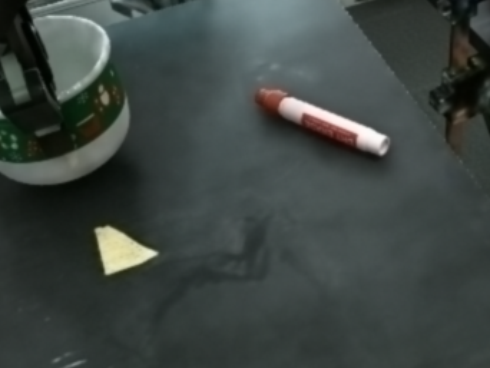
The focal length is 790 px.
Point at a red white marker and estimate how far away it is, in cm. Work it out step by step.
Pixel: (374, 142)
Endpoints: (279, 103), (388, 148)
Size in the image = √((388 − 279)² + (148 − 103)²) = 118 px
Real size ≈ 9.8 cm
Depth = focal length × real size / size in the image = 790 × 9.8 / 118 = 65.6 cm
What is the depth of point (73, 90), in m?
0.542
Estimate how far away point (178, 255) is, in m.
0.560
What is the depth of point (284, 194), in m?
0.591
